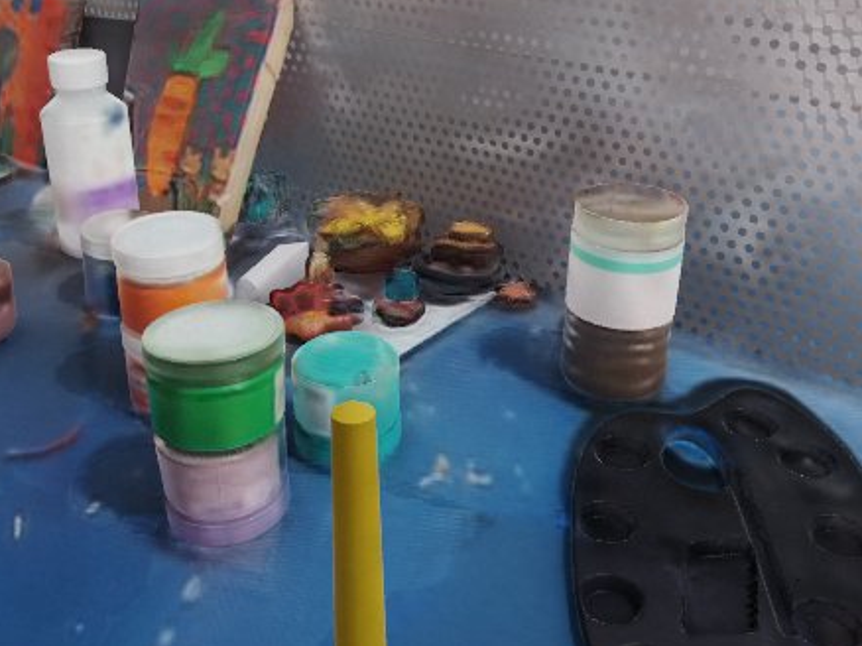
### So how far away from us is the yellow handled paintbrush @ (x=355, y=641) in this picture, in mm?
72

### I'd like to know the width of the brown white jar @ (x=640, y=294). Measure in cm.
6.2

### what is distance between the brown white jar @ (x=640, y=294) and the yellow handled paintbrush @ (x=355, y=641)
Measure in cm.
48.3

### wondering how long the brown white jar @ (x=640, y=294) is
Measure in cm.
13.0

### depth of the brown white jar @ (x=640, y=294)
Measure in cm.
53.4

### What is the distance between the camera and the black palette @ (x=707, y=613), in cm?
41.6

